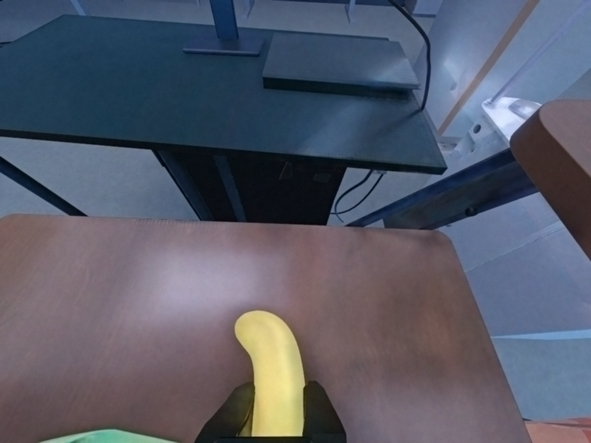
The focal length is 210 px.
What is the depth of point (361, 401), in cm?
14.0
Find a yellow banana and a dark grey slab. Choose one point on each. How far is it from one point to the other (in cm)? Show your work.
Yellow banana: at (278, 405), depth ≈ 10.1 cm
Dark grey slab: at (373, 75), depth ≈ 49.3 cm
Gap in the image plane ≈ 46.8 cm
Depth gap = 49.3 - 10.1 = 39.2 cm
Straight-line distance = √(gap in the image plane² + depth gap²) = √(46.8² + 39.2²) = 61.0 cm
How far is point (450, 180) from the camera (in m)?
0.15
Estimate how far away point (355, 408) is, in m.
0.14
